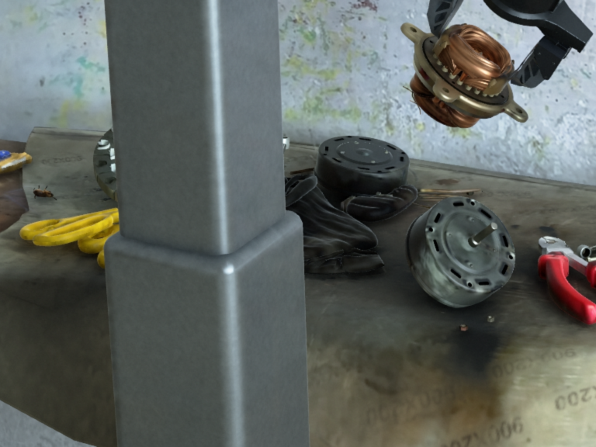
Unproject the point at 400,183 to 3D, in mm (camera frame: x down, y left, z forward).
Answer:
(-39, -100, 2186)

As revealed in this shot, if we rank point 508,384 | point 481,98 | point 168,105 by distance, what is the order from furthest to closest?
1. point 481,98
2. point 508,384
3. point 168,105

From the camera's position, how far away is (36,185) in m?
2.25

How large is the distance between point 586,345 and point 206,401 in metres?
0.35

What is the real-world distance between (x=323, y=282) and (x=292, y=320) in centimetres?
25.3

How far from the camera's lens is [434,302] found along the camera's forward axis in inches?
77.35

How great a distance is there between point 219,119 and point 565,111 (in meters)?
0.66

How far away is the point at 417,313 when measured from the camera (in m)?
1.95

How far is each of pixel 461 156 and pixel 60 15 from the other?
1.504ft

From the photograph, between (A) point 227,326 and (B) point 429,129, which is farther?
(B) point 429,129

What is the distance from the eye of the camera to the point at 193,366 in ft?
5.61

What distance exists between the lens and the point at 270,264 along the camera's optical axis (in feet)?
5.62

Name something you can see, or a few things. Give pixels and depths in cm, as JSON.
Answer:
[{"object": "grey fan motor", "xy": [439, 259], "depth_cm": 192.3}, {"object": "yellow scissors", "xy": [60, 233], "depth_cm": 208.7}, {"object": "copper wound stator", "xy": [444, 70], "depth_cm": 199.9}]

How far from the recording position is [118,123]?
1676 millimetres

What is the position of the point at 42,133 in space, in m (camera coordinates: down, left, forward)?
(-0.094, 0.268, 2.359)

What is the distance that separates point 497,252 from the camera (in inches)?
77.03

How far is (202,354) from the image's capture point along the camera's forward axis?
1702 millimetres

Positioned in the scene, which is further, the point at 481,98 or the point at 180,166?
the point at 481,98
